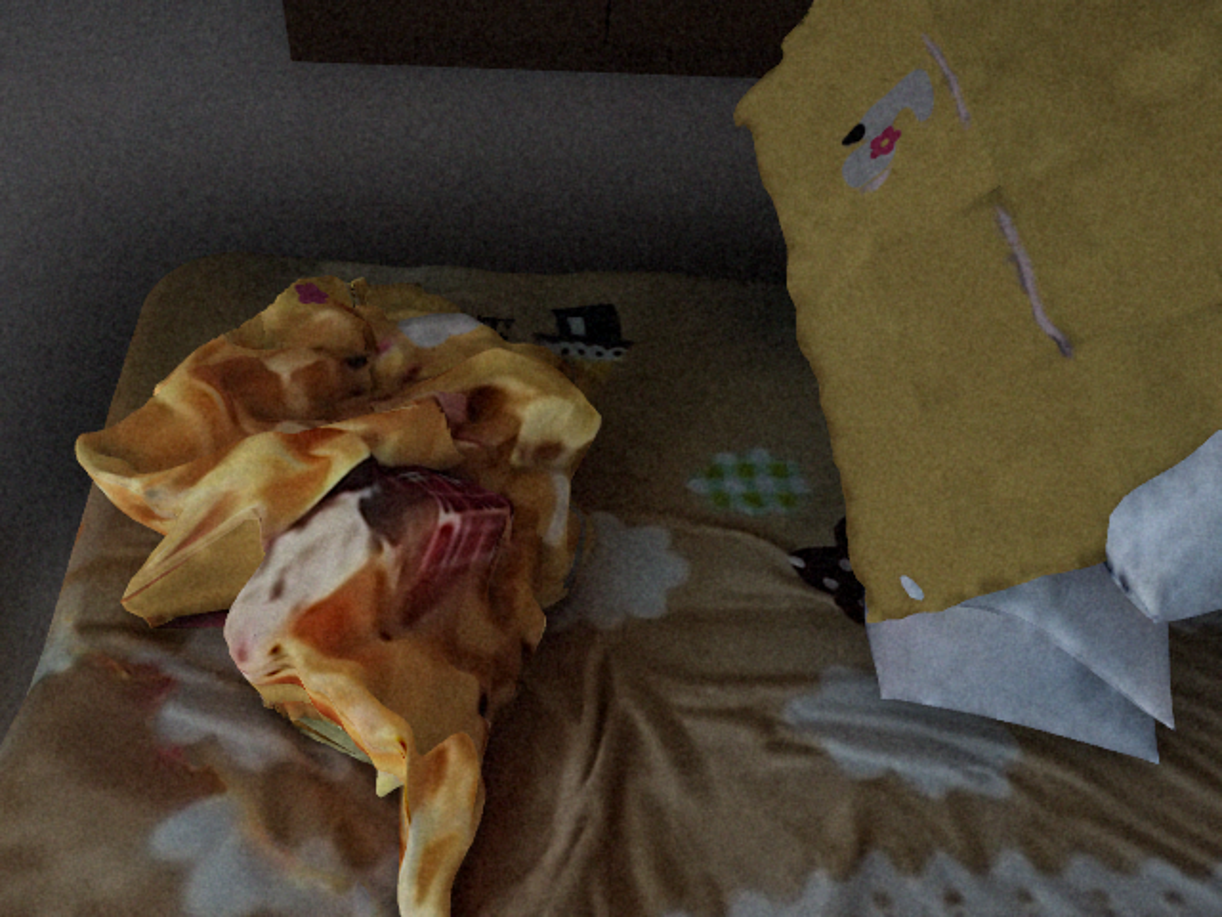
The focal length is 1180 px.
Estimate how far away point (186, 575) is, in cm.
98.5
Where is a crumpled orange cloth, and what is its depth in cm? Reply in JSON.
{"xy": [440, 778], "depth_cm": 91.5}
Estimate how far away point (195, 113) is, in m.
2.117
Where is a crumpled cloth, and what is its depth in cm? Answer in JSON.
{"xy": [306, 530], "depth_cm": 94.2}
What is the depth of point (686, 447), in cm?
130.4
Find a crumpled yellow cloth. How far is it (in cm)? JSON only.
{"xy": [522, 386], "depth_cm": 110.1}
